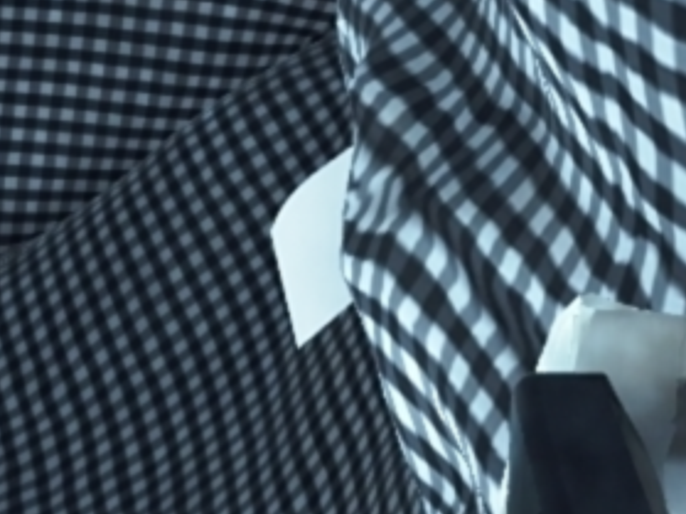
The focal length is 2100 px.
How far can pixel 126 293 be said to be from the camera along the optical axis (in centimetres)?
53.2

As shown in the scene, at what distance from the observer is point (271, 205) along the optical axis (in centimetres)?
51.9

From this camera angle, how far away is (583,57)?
23.5 centimetres

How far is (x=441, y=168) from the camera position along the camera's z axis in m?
0.279

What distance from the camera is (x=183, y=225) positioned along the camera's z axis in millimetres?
532

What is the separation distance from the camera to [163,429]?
0.496 m

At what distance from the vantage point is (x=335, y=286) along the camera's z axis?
0.324 metres

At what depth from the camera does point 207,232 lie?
52.7cm

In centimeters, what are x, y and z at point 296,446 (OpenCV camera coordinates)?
(-1.0, 3.9, 43.5)

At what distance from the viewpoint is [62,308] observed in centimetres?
54.6
